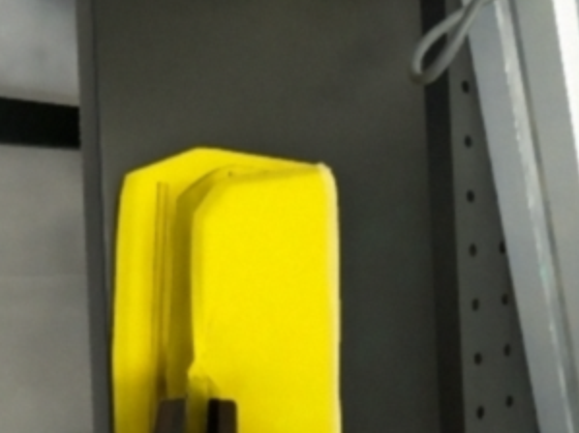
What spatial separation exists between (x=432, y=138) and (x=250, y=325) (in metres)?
0.15

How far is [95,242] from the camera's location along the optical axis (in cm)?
16.1

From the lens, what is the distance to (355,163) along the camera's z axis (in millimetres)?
231

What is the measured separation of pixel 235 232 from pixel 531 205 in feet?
0.56

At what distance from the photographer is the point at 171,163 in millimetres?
167

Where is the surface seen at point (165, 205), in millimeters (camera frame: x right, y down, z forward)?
(-40, -3, 163)

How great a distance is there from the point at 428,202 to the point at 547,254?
0.07 m

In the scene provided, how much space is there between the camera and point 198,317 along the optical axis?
0.466ft

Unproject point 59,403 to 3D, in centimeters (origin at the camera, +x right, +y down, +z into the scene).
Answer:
(-37.8, 30.6, 80.7)

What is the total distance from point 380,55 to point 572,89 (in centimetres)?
7.9

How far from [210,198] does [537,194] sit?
18.5cm

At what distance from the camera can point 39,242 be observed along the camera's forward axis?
808 mm

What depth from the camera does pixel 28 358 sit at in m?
0.78

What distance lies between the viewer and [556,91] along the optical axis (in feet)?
0.80

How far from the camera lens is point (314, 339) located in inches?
6.36

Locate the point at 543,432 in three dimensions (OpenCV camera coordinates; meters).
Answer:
(0.129, 0.113, 0.286)

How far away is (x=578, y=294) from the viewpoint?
25.7cm
